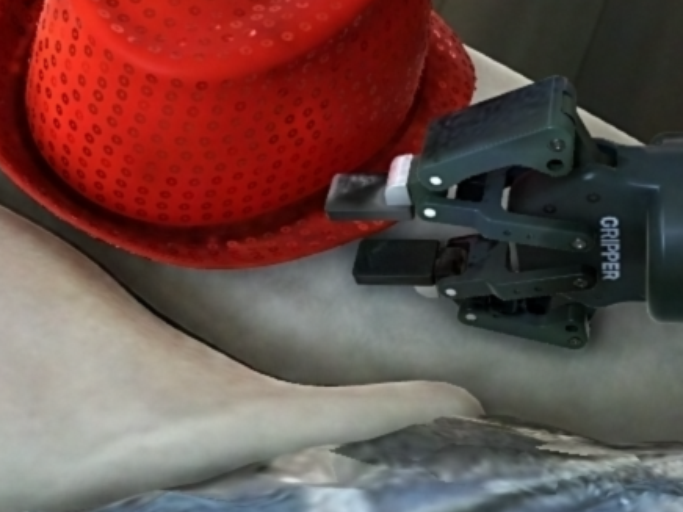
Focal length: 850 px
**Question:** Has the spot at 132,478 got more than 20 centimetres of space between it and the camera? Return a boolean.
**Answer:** True

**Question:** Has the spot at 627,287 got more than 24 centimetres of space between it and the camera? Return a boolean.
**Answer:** True

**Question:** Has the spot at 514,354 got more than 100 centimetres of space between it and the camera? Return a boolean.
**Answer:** False

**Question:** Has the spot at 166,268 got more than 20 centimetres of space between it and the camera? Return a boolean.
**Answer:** True

